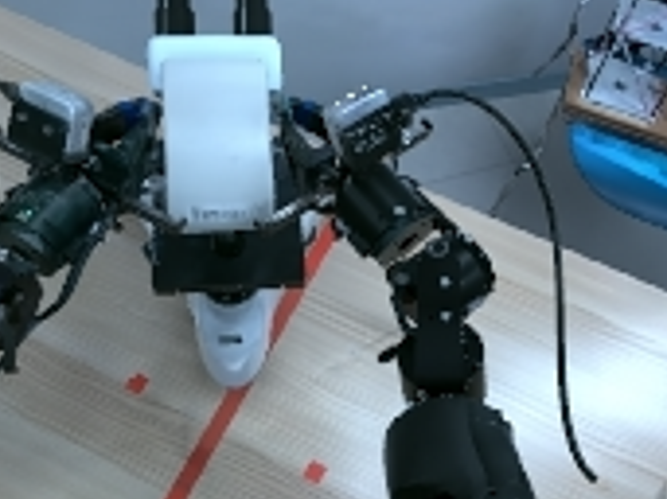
What's the distance from my viewpoint to the spot at column 466, row 341? Reply in plain English. Answer: The spot at column 466, row 341 sits about 47.5 cm away.
Depth order question: does the spot at column 403, row 56 come after the spot at column 446, row 309 going away from the camera? Answer: yes
Give me the depth of the spot at column 306, row 111. Reply in plain English. Answer: 59.6 cm, roughly.
Check whether the distance from the camera to the spot at column 563, row 146 exceeds 300 cm. Answer: no
If I'm looking through this camera, how far away is the spot at column 657, row 411? Reply in plain English. Answer: The depth is 83.7 cm.
